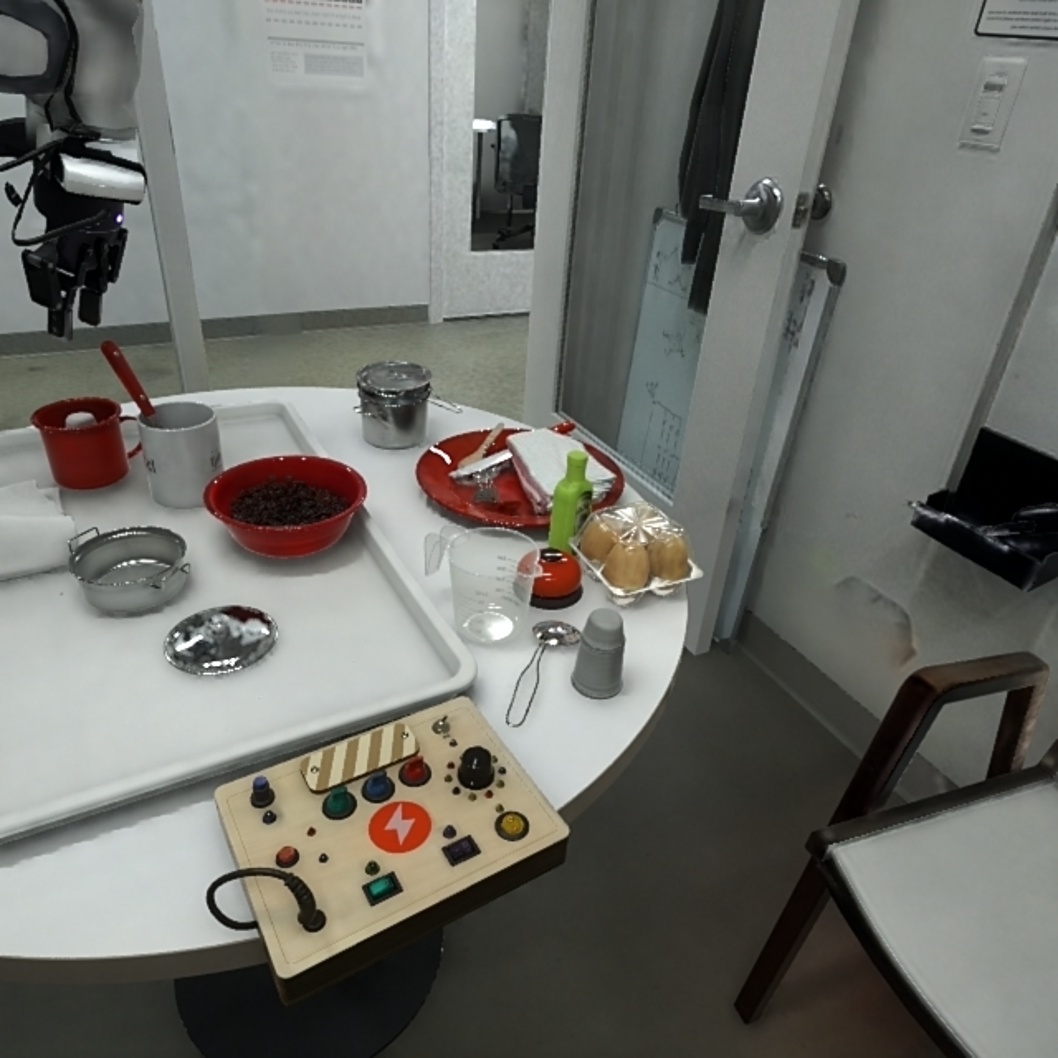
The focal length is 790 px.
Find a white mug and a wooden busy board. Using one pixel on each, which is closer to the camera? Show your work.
White mug: pixel (176, 471), depth: about 85.2 cm
Wooden busy board: pixel (430, 791), depth: about 54.0 cm
Depths: 54.0 < 85.2
Answer: wooden busy board
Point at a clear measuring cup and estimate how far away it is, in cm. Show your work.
Location: (506, 557)
Opposite edges: (477, 641), (485, 527)
Size in the image = sqrt((485 - 477)^2 + (641 - 527)^2) = 114 px
Actual size: about 10.6 cm
Distance from the camera = focal length * actual size / size in the image = 790 * 10.6 / 114 = 73.5 cm
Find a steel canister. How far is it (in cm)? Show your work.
Location: (386, 430)
Opposite edges: (362, 419), (428, 422)
Size in the image = sqrt((428 - 362)^2 + (422 - 419)^2) = 66 px
Actual size: about 8.7 cm
Distance from the camera = focal length * actual size / size in the image = 790 * 8.7 / 66 = 104.1 cm
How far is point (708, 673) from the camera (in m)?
1.83
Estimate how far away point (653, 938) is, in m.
1.26
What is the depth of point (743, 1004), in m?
1.16
